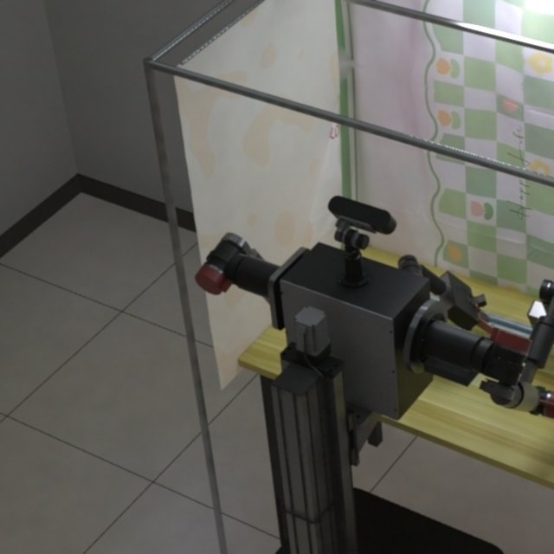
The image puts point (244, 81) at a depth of 13.0 ft.
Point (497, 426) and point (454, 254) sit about 2.1 ft from each other.
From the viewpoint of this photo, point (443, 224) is 14.6 ft away.
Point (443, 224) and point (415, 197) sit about 0.3 ft from each other.
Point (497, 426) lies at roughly 13.3 ft from the camera.
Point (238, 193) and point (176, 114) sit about 5.6 ft from each other.
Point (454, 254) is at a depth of 14.8 ft.
